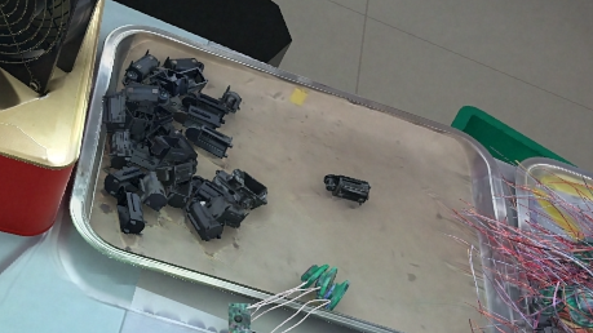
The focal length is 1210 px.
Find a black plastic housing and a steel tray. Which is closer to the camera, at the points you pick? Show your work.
Black plastic housing: pixel (352, 185), depth ≈ 94.4 cm
Steel tray: pixel (80, 204), depth ≈ 82.6 cm
Depths: 82.6 < 94.4
Answer: steel tray
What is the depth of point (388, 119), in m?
1.023
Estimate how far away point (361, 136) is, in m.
1.015
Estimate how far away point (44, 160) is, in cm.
78.3
